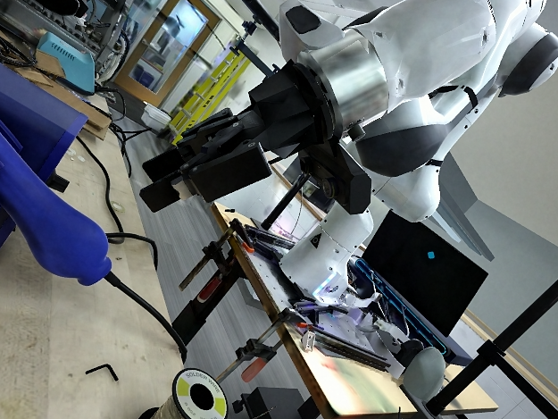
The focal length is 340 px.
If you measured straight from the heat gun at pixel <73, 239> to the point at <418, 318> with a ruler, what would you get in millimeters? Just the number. 1031
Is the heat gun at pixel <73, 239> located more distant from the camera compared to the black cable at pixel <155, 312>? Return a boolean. False
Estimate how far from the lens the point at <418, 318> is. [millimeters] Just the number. 1064
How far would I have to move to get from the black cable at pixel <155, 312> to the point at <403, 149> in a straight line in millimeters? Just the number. 322
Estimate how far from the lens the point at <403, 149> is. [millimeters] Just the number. 386
